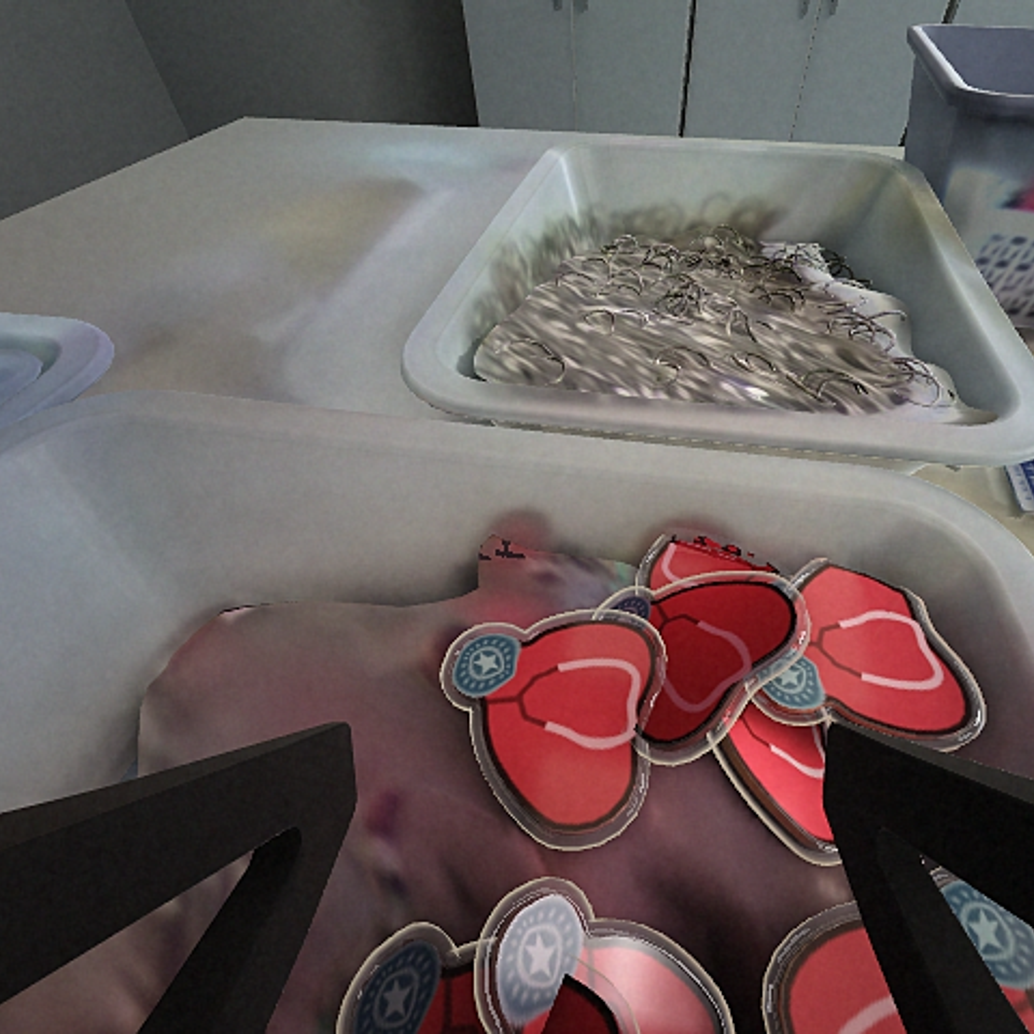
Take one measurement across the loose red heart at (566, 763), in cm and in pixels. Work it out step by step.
Actual size ≈ 5.3 cm
Edge pixels: (546, 618), (578, 850)
Size in the image = √((578 − 546)² + (850 − 618)²) = 234 px
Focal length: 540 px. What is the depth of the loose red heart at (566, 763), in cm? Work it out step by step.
Depth = focal length × actual size ÷ size in the image = 540 × 5.3 ÷ 234 = 12.2 cm
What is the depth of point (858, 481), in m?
0.17
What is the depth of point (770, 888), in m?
0.12
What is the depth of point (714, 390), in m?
0.22
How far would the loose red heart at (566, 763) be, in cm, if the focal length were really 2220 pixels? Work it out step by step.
Depth = focal length × actual size ÷ size in the image = 2220 × 5.3 ÷ 234 = 50.3 cm
